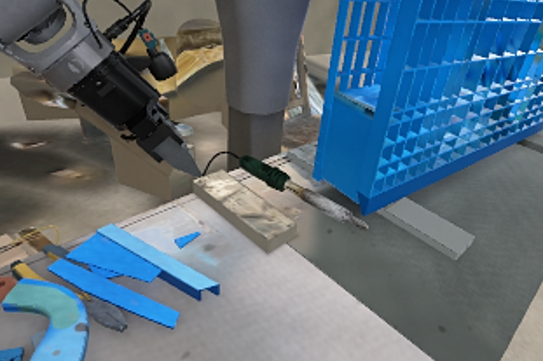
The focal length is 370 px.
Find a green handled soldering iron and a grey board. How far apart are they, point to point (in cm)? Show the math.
Green handled soldering iron: at (274, 182), depth ≈ 75.2 cm
Grey board: at (444, 236), depth ≈ 70.3 cm
Offset across the image ≈ 34.2 cm
Depth offset = 75.2 - 70.3 = 4.9 cm
Straight-line distance = sqrt(offset across the image^2 + depth offset^2) = sqrt(34.2^2 + 4.9^2) = 34.5 cm
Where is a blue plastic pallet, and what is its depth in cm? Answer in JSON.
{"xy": [468, 91], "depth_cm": 76.6}
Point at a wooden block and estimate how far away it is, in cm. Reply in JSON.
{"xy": [222, 194], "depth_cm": 69.0}
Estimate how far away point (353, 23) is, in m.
0.65
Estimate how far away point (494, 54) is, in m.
0.78
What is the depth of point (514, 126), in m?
1.07
